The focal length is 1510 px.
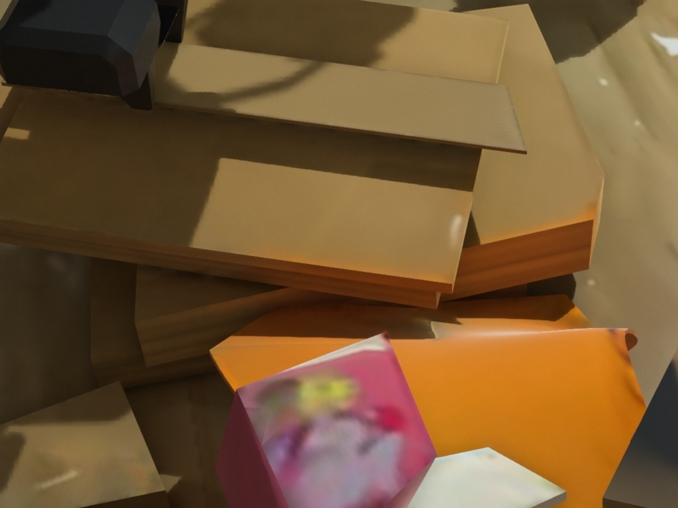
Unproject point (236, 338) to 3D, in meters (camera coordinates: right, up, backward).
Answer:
(-0.047, -0.039, -0.689)

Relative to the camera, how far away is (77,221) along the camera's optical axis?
0.696 metres

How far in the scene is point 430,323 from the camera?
0.715 metres

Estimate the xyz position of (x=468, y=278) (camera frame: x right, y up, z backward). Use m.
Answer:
(0.063, -0.012, -0.733)

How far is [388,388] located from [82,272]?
0.302 meters

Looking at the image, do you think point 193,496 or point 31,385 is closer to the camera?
point 193,496

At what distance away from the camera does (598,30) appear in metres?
0.913

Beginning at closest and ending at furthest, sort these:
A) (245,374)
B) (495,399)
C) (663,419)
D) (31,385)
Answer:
1. (663,419)
2. (495,399)
3. (245,374)
4. (31,385)

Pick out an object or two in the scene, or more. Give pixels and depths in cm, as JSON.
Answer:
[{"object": "brown board strip", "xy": [216, 73], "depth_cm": 72.9}]

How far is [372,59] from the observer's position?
0.758 metres

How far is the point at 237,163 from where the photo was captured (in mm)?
716

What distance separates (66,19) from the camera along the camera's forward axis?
60.8 centimetres

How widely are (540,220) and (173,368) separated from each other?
19.6 centimetres

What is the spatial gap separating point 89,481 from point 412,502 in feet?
0.639

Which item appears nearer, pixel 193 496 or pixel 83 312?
pixel 193 496

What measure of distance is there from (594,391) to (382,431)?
4.18 inches

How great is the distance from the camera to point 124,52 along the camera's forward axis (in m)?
0.604

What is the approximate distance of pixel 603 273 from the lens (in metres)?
0.787
